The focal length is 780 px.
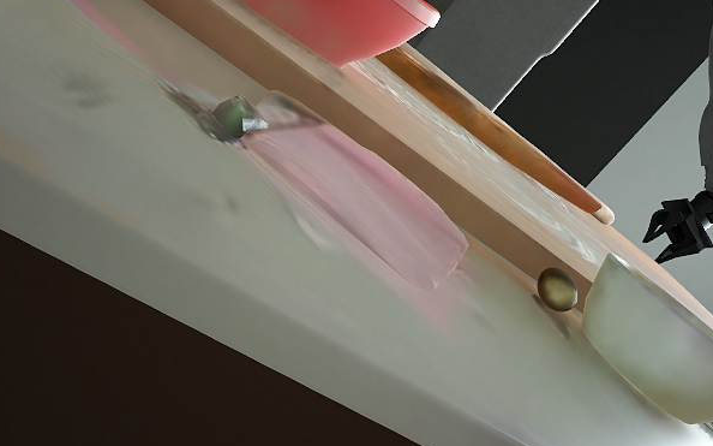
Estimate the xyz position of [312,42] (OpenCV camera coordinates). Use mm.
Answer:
(-23, -93, 399)

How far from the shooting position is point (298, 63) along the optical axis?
35.7cm

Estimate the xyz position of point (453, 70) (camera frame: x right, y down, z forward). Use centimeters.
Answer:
(13.5, -21.3, 108.7)

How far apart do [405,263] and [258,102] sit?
0.302ft

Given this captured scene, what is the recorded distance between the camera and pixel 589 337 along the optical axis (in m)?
0.396

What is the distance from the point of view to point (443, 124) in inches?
23.08

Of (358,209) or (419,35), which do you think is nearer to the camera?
(358,209)

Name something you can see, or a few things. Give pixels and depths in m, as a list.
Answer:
- pink paper sheet (376, 202): 0.305 m
- red handled bowl (361, 22): 0.385 m
- wooden rolling pin (493, 135): 0.687 m

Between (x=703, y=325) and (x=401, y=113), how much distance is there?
0.214 meters

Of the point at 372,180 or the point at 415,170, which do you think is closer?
the point at 372,180

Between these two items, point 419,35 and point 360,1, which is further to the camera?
point 419,35

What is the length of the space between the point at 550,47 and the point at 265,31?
2.661 ft

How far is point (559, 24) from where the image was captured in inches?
42.62

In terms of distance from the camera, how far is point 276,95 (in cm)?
32.7

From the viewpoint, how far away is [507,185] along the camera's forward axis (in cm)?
54.8

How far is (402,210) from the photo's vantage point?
323 mm

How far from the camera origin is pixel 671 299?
45.3 cm

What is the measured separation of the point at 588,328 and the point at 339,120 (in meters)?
0.166
